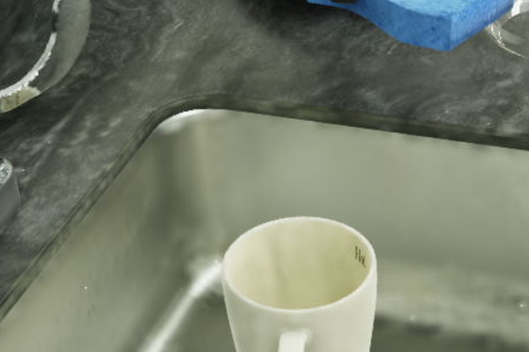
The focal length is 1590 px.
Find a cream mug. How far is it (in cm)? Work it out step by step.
Position in the image: (287, 336)
Edges: (230, 325), (372, 325)
Size in pixels = 372 − 230 = 142 px
True size ≈ 8.5 cm
Depth = focal length × true size / size in pixels = 1590 × 8.5 / 142 = 95.2 cm
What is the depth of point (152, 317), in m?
1.06
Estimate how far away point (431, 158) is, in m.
1.03
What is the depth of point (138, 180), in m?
1.03
